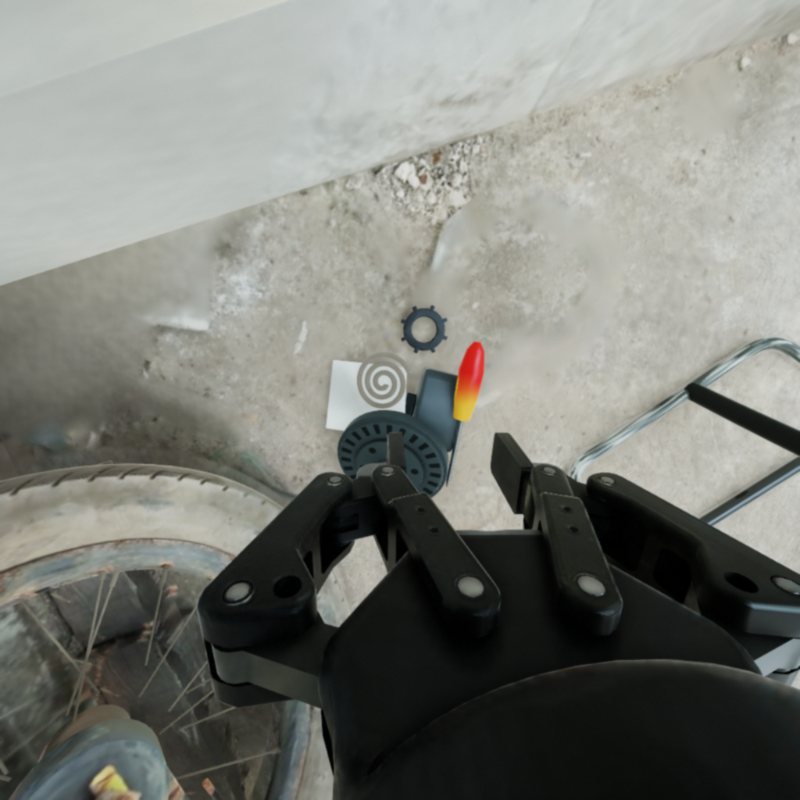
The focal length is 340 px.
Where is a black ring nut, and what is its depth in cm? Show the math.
Pixel: (441, 336)
Edges: (424, 307), (424, 350)
Apparent span = 350 - 307 = 43 px
Physical span ≈ 4.6 cm
Depth = focal length * physical span / apparent span = 340 * 4.6 / 43 = 36.4 cm
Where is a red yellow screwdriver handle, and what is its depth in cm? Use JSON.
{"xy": [473, 362], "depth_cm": 31.8}
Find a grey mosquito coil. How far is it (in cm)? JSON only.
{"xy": [399, 394], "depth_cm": 35.3}
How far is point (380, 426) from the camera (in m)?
0.338
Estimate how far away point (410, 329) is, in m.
0.373
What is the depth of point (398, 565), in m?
0.085
